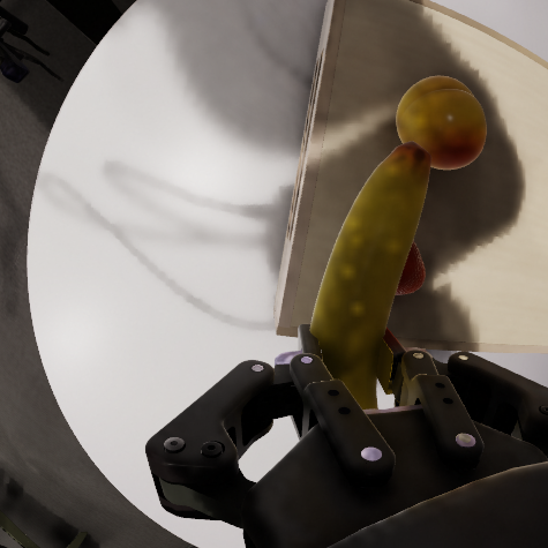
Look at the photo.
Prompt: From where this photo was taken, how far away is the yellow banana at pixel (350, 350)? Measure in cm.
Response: 14.1 centimetres

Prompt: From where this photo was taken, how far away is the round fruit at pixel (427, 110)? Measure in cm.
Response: 15.9 centimetres

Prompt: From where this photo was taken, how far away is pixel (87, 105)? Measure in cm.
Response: 24.2 centimetres

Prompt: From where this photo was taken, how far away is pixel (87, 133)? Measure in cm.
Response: 24.8 centimetres

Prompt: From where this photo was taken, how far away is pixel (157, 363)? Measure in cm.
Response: 30.0 centimetres

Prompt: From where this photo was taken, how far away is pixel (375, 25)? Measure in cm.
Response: 19.0 centimetres

